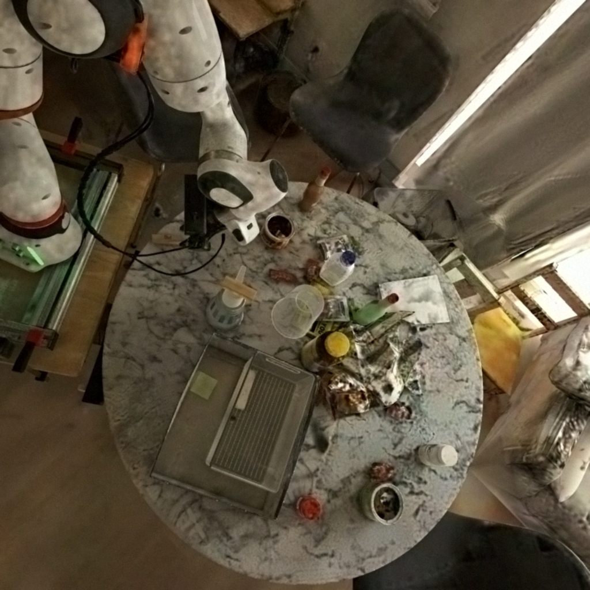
Say whether the snack bag located at column 332, row 378 sits closer to the lens than the chair located at column 409, row 49 does.
1. Yes
2. No
1

what is distance between the green note located at column 205, row 380 and the snack bag located at column 332, row 378
1. 0.303m
2. 0.652m
3. 0.445m
1

the camera and the clear plastic bin located at column 256, row 439 more than 0.4m apart?
1. No
2. Yes
2

Judge whether the surface at column 363, row 378 lies more than 0.5m away from the camera.
1. Yes
2. No
1

i need the depth for the green note located at column 205, row 380
1. 0.543m
2. 0.953m
2

Camera distance of the surface at column 344, row 517?
1. 0.951m
2. 0.203m
3. 0.439m
4. 2.060m
1

How far is the surface at column 50, row 51 from me, looking through this camera?
1. 1.005m
2. 1.967m
2

